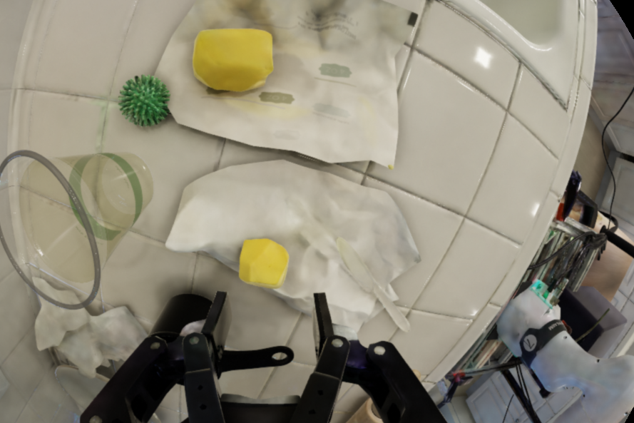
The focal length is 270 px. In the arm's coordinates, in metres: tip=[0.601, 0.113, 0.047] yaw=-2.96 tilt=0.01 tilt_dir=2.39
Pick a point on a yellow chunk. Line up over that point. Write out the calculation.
Yellow chunk: pixel (272, 264)
Going straight down, the gripper lands at: (272, 281)
Gap right in the picture ~ 0.000 m
Gap up in the picture ~ 0.009 m
Picture right, in the arm's axes = (cos(yaw), sin(yaw)) = (cos(-2.96), sin(-2.96)) = (-0.984, -0.181)
Picture up, in the arm's axes = (-sin(yaw), cos(yaw)) = (0.181, -0.984)
Move = gap right * picture right + gap up * picture up = 0.000 * (-0.984, -0.181) + 0.009 * (0.181, -0.984) = (0.002, -0.009) m
New position = tip + move = (0.601, 0.113) + (0.002, -0.009) = (0.603, 0.104) m
Length of the move = sqrt(0.002**2 + (-0.009)**2) = 0.009 m
Lined up to begin with (within 0.02 m)? 0.009 < 0.02, so yes
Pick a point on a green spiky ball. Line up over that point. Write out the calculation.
Green spiky ball: pixel (135, 105)
Going straight down, the gripper lands at: (272, 281)
Gap right in the picture ~ -0.092 m
Gap up in the picture ~ 0.122 m
Picture right, in the arm's axes = (cos(yaw), sin(yaw)) = (cos(-2.96), sin(-2.96)) = (-0.984, -0.181)
Picture up, in the arm's axes = (-sin(yaw), cos(yaw)) = (0.181, -0.984)
Move = gap right * picture right + gap up * picture up = -0.092 * (-0.984, -0.181) + 0.122 * (0.181, -0.984) = (0.113, -0.103) m
New position = tip + move = (0.601, 0.113) + (0.113, -0.103) = (0.714, 0.010) m
Length of the move = sqrt(0.113**2 + (-0.103)**2) = 0.153 m
Lined up to begin with (within 0.02 m)? 0.153 >= 0.02, so no
